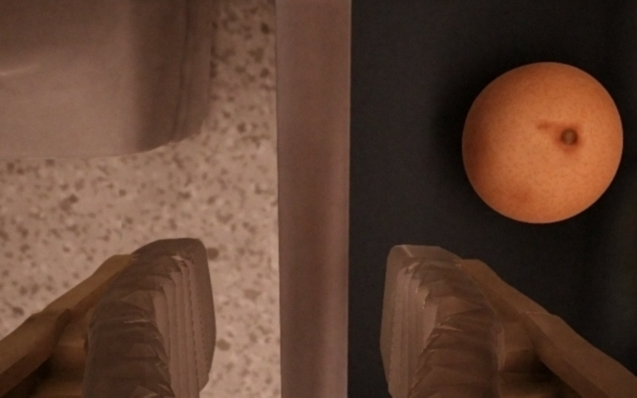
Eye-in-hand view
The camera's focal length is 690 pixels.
Relative to where the gripper currently aims, the round fruit lies 8.0 cm to the right and 1.7 cm up.
Distance from the fingertips to the surface at <522, 181>: 11.9 cm.
From the viewpoint of this photo, the round fruit is 22.9 cm away.
Only counting the approach direction, the surface at <35, 46> is forward of the fingertip plane by 36.4 cm.
The surface at <587, 169> appears at a camera distance of 23.1 cm.
For alignment with the surface at <35, 46>, the direction of travel is left.
